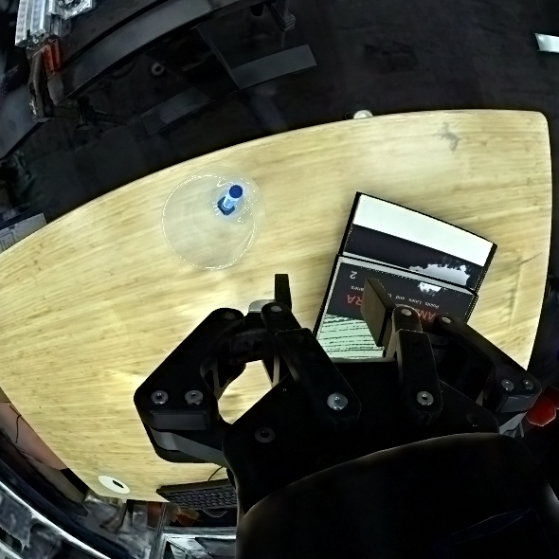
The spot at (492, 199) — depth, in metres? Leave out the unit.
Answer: 0.346
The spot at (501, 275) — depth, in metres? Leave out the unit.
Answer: 0.389
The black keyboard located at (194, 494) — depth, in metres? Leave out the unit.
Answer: 0.594
